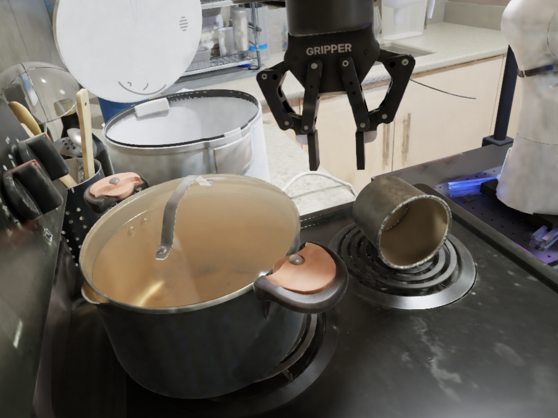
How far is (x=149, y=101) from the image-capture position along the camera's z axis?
2.498ft

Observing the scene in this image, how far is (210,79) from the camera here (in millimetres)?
1652

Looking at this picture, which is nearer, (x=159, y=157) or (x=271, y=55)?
(x=159, y=157)

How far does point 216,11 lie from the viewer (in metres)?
1.767

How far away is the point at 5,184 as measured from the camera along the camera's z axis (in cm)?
34.7

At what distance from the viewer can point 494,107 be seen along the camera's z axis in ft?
5.969

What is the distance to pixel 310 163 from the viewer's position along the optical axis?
40.3cm

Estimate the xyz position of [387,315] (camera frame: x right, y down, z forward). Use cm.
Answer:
(12.8, 12.5, 51.5)

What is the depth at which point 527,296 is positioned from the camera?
1.725 feet

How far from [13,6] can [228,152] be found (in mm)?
892

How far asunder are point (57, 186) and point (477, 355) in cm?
51.4

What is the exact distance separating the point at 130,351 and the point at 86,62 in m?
0.485

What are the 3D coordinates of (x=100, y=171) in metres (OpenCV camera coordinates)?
(-0.268, -0.057, 0.603)

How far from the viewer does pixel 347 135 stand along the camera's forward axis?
161.7cm

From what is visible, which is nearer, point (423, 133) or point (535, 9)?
point (535, 9)

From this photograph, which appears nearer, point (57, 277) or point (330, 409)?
point (330, 409)

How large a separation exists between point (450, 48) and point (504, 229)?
1145 mm
